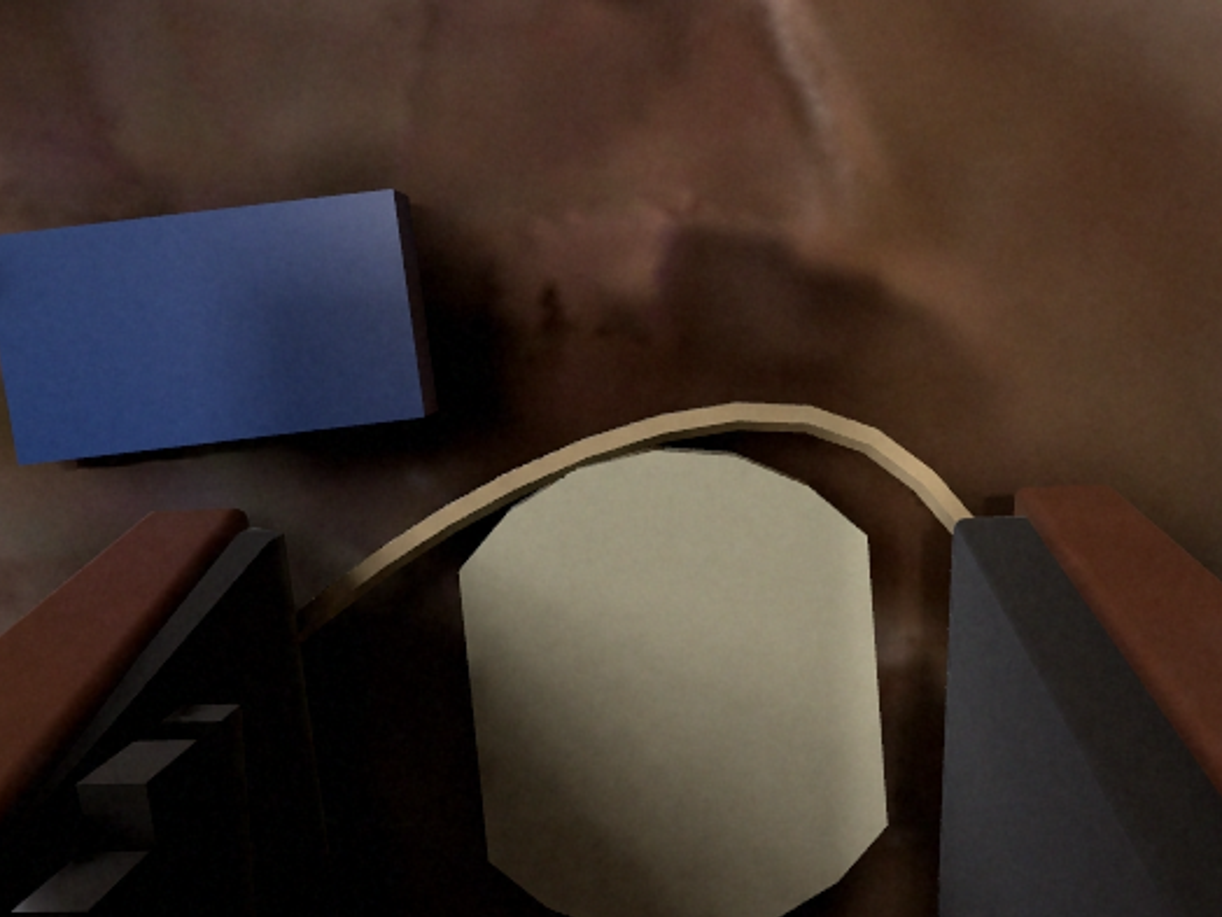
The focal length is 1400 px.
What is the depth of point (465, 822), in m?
0.069
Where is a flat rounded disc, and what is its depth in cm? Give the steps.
Location: (605, 796)
Endpoints: (485, 817), (908, 452)
Apparent size = √((908 - 485)² + (817 - 452)²) = 559 px
Physical size ≈ 2.6 cm
Depth = focal length · physical size / apparent size = 1400 · 2.6 / 559 = 6.5 cm
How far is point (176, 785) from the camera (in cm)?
4.2
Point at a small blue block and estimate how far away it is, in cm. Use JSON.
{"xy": [276, 330], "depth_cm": 6.1}
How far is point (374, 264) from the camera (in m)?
0.061
